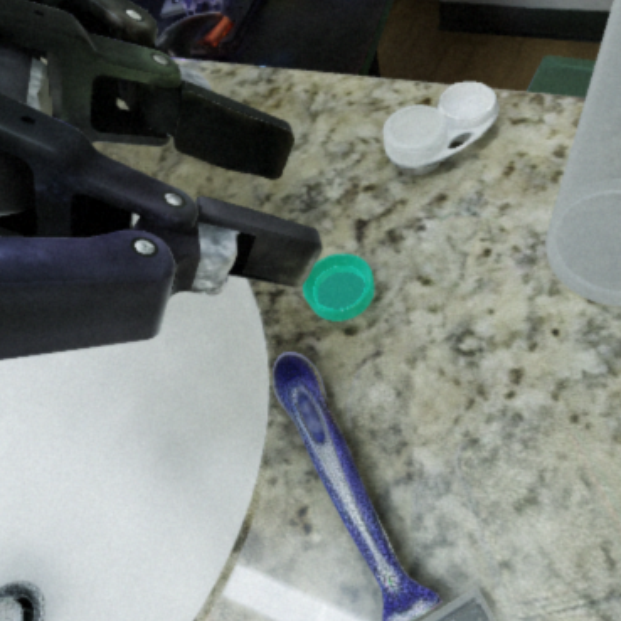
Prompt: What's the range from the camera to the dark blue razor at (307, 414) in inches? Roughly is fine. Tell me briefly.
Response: Looks like 6 inches.

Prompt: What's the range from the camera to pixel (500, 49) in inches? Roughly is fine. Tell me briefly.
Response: Looks like 66 inches.

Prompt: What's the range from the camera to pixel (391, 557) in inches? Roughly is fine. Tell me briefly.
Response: Looks like 4 inches.

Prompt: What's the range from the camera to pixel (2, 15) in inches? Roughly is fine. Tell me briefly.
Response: Looks like 5 inches.

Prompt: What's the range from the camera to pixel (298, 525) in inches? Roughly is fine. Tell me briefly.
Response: Looks like 6 inches.

